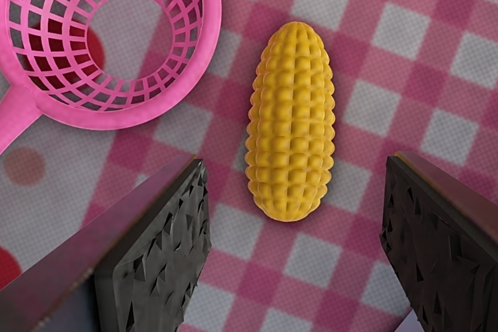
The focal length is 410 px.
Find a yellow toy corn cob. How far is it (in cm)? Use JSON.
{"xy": [287, 177], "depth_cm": 12.3}
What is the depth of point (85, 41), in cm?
14.6
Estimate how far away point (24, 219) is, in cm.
14.6
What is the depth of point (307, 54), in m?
0.12
